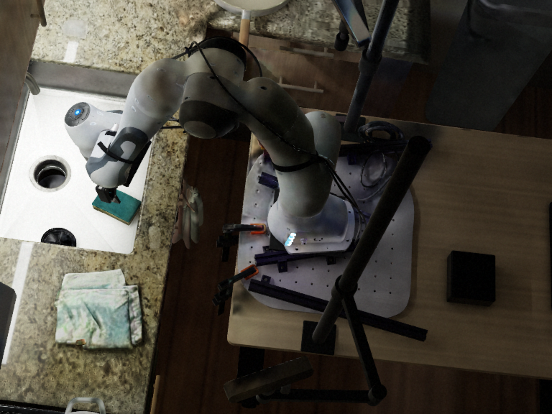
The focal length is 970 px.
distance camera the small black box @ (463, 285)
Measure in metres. The small black box @ (463, 285) sits about 2.45 m away.
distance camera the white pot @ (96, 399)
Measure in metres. The white pot @ (96, 399) sits about 2.13 m away.
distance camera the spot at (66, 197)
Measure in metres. The spot at (66, 197) sits about 2.65 m away.
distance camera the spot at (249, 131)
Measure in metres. The spot at (249, 131) sits about 3.37 m away.
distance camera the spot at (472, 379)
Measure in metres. The spot at (472, 379) sits about 3.30 m away.
